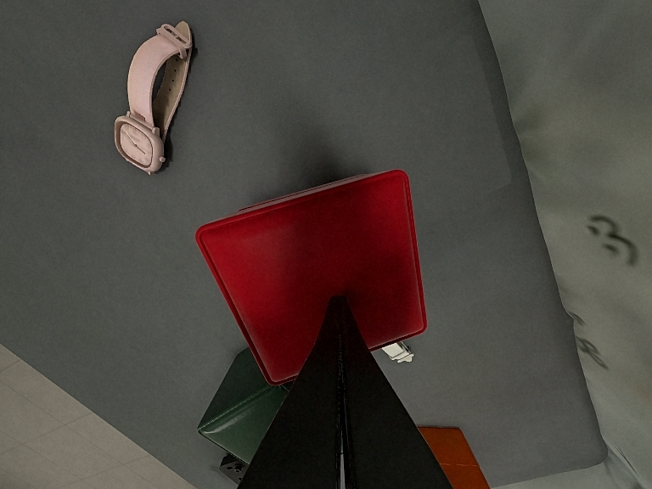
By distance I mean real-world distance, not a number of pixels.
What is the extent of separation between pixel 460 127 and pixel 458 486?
35.7cm

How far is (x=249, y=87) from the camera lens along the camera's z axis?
14.8 centimetres

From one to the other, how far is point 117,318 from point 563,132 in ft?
1.398

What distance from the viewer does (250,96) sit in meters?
0.150

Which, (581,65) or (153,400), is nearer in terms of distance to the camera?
(581,65)

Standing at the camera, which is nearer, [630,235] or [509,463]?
[630,235]

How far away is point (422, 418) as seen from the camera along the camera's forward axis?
0.858ft

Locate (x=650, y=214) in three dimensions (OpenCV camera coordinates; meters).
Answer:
(0.164, -0.015, 0.100)

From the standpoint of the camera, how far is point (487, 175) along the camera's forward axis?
161mm

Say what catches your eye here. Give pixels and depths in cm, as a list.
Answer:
- red watch case (373, 218): 9.3 cm
- pink watch (149, 132): 14.4 cm

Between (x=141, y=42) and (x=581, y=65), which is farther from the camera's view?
(x=141, y=42)

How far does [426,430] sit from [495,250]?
252 millimetres

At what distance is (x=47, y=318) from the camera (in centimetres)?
23.2

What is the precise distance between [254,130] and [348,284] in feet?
0.467

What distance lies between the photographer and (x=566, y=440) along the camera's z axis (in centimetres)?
26.4

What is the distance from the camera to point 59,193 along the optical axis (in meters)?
0.181

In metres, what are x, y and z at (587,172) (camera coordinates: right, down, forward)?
(0.156, -0.043, 0.118)

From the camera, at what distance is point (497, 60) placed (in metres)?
0.136
